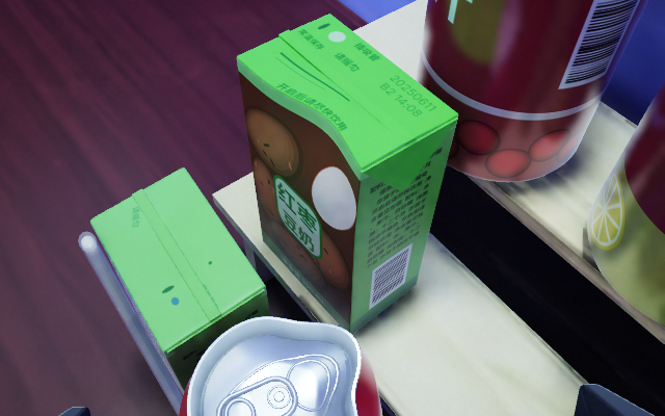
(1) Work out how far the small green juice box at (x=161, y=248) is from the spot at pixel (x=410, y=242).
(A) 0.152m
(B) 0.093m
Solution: (B) 0.093m
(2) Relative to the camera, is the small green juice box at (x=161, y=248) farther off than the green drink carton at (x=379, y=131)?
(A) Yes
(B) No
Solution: (A) Yes
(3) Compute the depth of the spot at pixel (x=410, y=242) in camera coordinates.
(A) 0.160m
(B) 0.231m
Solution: (B) 0.231m
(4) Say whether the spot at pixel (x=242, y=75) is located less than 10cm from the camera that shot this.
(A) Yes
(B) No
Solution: (B) No
